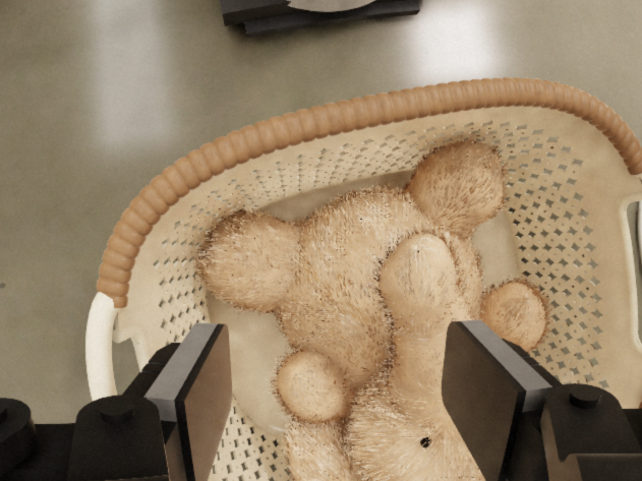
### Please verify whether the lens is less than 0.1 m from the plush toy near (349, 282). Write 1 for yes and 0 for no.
0

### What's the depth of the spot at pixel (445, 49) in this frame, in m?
0.338

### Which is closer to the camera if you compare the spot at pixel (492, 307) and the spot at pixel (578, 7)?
spot at pixel (492, 307)

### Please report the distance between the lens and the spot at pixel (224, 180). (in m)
0.203

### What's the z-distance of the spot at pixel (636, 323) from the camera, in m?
0.229

